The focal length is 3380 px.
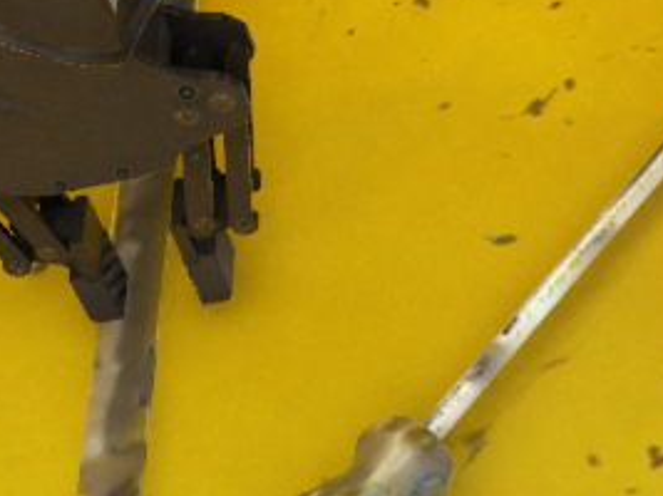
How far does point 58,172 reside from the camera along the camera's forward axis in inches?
33.01

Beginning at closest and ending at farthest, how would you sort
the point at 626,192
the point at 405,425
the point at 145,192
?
the point at 405,425 → the point at 626,192 → the point at 145,192

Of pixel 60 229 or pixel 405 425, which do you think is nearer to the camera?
pixel 405 425

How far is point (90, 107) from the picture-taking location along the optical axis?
82.3cm

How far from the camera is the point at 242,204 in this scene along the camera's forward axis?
0.848 meters

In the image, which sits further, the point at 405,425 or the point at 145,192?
the point at 145,192

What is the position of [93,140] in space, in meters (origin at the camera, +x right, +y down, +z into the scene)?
(-0.059, -0.027, 0.831)

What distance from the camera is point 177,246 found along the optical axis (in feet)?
2.819

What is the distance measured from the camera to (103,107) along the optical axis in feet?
2.700

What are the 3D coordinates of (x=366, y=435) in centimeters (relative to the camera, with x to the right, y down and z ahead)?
(0.8, 4.4, 79.7)

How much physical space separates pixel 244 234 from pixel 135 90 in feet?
0.186

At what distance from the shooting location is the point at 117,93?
2.689ft

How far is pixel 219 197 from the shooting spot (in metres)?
0.855

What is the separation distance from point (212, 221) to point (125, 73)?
0.055 metres

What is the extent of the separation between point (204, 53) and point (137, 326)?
3.30 inches

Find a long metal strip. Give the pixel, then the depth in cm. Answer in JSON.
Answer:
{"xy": [120, 465], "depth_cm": 84.5}

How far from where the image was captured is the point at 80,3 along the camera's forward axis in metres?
0.800

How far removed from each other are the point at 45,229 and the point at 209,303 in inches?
1.91
